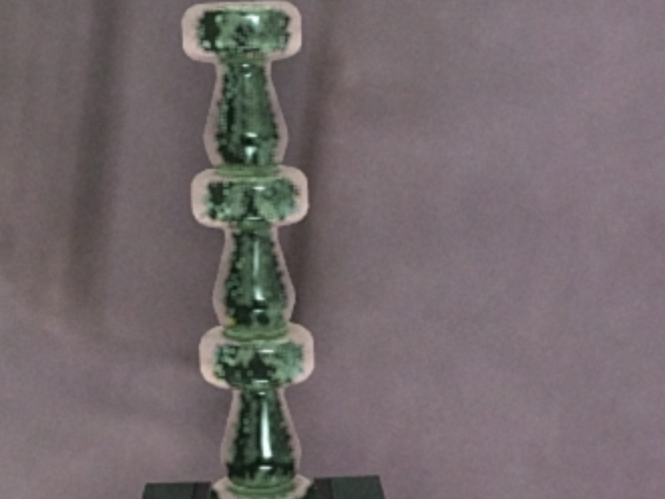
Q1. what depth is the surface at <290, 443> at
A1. 150 millimeters from the camera.

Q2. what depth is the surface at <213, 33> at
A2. 140 millimeters from the camera.

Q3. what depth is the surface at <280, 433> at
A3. 149 millimeters from the camera.

